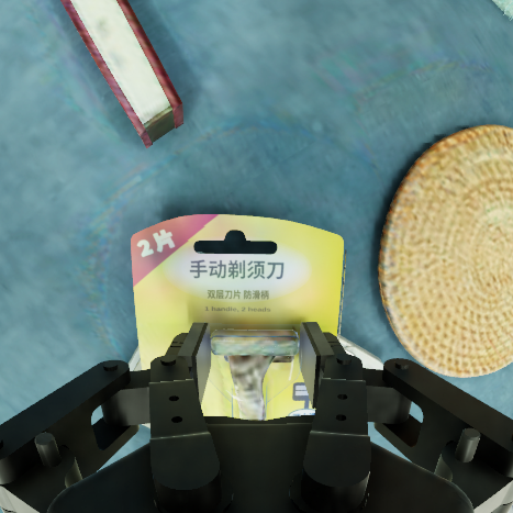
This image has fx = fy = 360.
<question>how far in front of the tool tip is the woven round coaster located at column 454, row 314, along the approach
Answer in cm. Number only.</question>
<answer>3.4</answer>
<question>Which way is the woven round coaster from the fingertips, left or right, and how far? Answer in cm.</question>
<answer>right 11.8</answer>
